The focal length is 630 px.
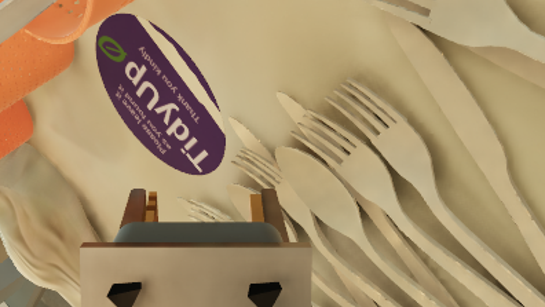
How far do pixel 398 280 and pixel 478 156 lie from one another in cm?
8.8

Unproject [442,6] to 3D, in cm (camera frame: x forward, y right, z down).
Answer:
(22.5, 6.0, -5.2)

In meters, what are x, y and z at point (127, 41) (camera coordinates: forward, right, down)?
(0.381, -0.090, -0.069)

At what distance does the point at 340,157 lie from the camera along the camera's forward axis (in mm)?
307

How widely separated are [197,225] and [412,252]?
0.797 ft

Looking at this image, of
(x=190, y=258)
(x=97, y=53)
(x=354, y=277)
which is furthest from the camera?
(x=97, y=53)

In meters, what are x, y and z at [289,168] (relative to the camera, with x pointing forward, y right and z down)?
(0.332, 0.009, 0.008)

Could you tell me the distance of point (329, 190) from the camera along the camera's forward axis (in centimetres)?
33.0

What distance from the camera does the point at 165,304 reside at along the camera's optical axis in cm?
7.4

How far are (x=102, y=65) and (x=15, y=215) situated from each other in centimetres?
23.9

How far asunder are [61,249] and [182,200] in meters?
0.20

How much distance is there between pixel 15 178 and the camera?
1.879 feet

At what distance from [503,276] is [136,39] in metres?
0.23

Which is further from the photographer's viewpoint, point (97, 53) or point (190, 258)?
point (97, 53)

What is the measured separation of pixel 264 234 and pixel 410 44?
0.586ft

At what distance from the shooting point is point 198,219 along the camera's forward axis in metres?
0.43

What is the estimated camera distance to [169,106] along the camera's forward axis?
0.39m

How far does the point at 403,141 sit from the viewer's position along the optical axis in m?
0.28

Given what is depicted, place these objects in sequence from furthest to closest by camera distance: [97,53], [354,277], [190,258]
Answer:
[97,53] → [354,277] → [190,258]

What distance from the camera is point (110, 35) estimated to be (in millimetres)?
389

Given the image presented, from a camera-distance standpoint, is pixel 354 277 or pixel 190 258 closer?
pixel 190 258

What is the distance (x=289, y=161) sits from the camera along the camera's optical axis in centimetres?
33.0
